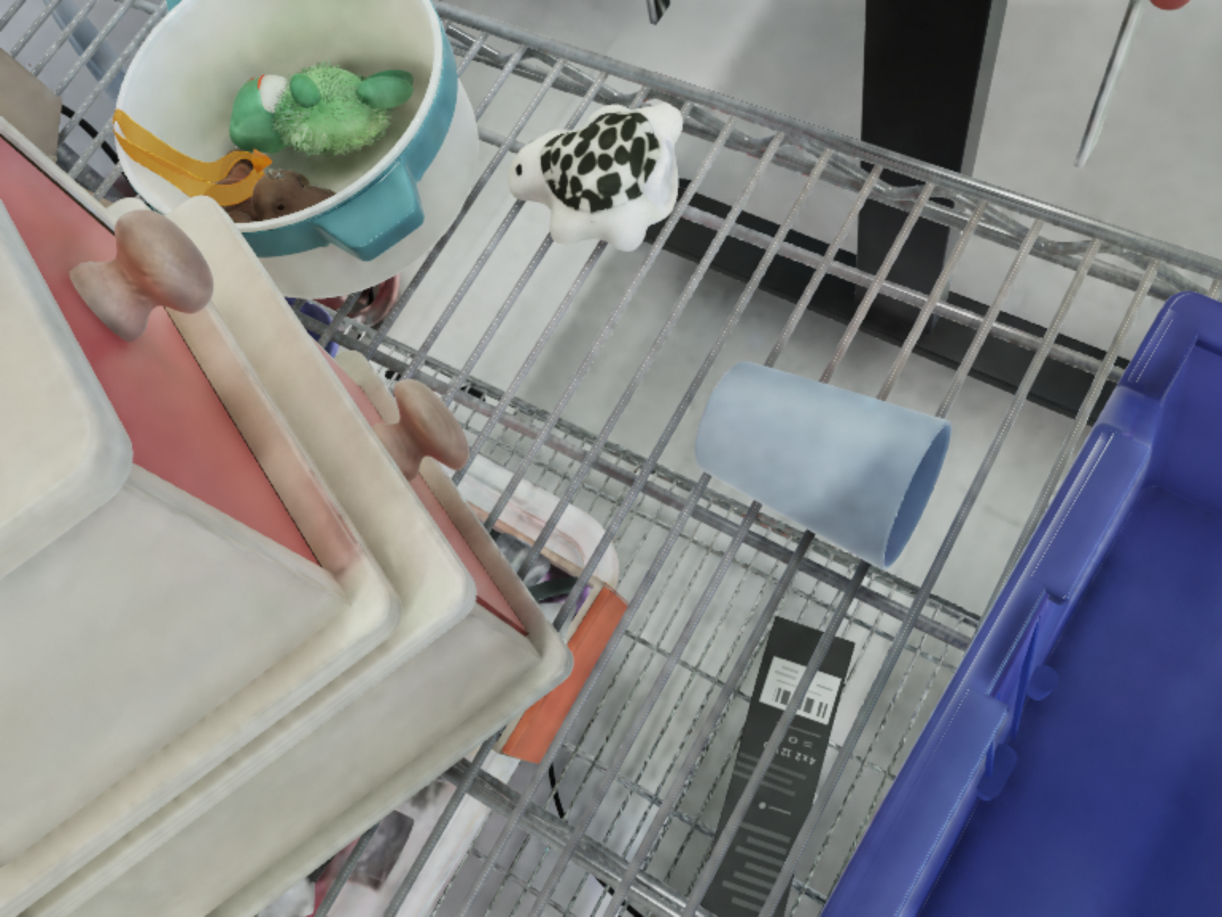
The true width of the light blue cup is 4.3 cm.
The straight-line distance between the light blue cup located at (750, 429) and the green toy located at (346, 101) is 21.8 cm.
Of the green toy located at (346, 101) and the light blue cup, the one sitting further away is the green toy.
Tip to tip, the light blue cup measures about 7.9 cm.
